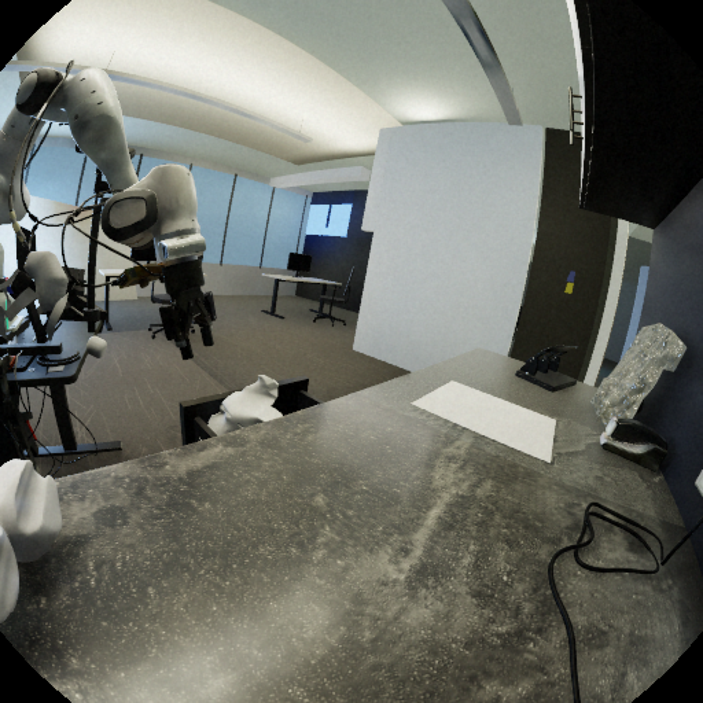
Query: How far away does the white paper sheet seen at (488, 420) sit from the point where this was shot, in centimetres?
Result: 51.8
Query: Checking: how far is the black power cord seen at (591, 569) from my camera right now, in centimetres?
Result: 18.5
Query: Do you think the small stapler seen at (651, 451) or the hole punch seen at (551, 382) is closer to the camera?
Result: small stapler
Query: Ranking point (216, 567) and point (411, 548) by distance from the camera, which comes out farther?
Result: point (411, 548)
Query: So which is further, point (543, 527) or point (367, 619)?
Result: point (543, 527)
Query: If I'm looking through this camera, how far away is point (201, 617), in centimetres?
Result: 13.2
